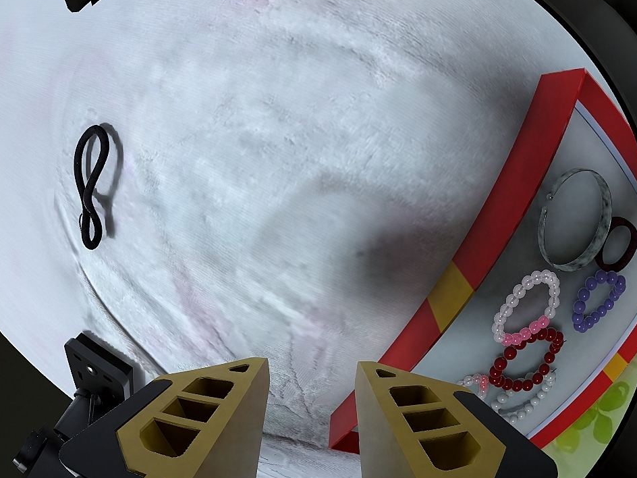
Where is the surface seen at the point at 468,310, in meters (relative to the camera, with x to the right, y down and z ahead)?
(0.087, 0.042, 0.145)

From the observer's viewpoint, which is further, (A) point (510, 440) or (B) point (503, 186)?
(B) point (503, 186)

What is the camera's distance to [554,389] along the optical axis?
0.181m

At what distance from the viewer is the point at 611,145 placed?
3.73 inches

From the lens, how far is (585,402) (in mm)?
167

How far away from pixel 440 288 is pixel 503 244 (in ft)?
0.147

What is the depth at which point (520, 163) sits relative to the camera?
10.2 centimetres

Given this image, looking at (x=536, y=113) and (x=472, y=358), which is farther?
(x=472, y=358)

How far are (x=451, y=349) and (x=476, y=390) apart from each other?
6.4cm

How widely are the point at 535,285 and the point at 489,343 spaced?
0.049 m

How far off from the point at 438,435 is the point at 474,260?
91 mm

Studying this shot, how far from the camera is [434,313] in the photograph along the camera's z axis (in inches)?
5.07

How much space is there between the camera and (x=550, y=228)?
4.85 inches

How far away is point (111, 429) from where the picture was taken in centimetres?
3.5

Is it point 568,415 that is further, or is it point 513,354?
point 568,415

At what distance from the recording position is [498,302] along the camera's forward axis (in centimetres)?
14.2

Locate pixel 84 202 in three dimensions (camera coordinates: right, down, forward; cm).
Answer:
(-13.1, -2.0, 11.9)
